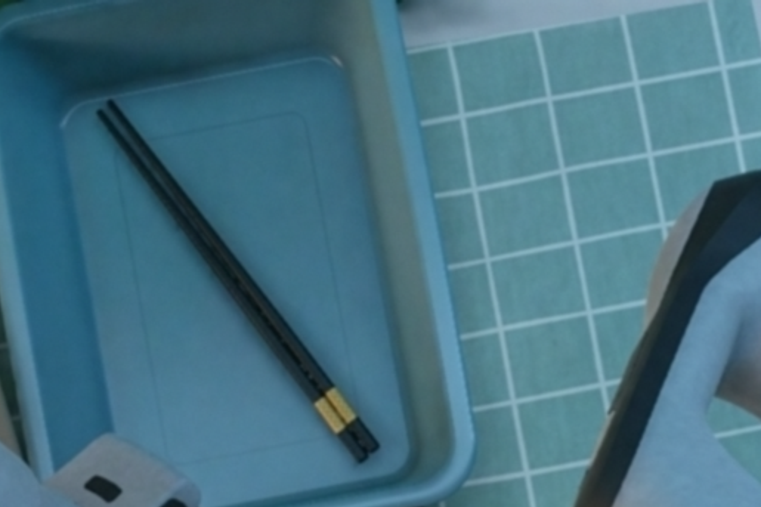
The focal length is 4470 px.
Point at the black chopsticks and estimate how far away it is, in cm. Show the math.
Position in the image: (305, 354)
Opposite edges: (107, 100), (376, 450)
Size in pixels = sqrt((376 - 107)^2 + (450 - 100)^2) = 441 px
Actual size ≈ 24.2 cm
Depth = focal length * actual size / size in pixels = 4470 * 24.2 / 441 = 245.3 cm
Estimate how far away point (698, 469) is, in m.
1.76
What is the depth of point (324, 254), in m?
2.40
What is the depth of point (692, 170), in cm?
240.5
